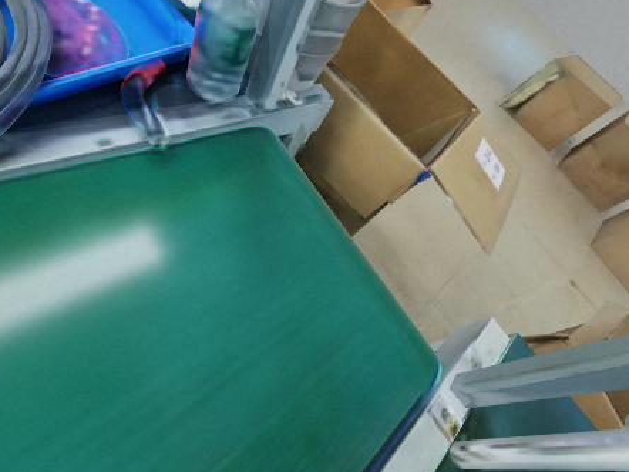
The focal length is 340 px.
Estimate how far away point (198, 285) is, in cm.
33.4
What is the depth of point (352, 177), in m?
0.66
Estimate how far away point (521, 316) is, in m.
1.64
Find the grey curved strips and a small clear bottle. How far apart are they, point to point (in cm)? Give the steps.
Grey curved strips: pixel (23, 77), depth ≈ 30.2 cm
Small clear bottle: pixel (221, 61), depth ≈ 40.0 cm
Offset in the image plane ≈ 15.4 cm
Depth offset = 40.0 − 30.2 = 9.8 cm
Total distance = √(offset in the image plane² + depth offset²) = √(15.4² + 9.8²) = 18.3 cm
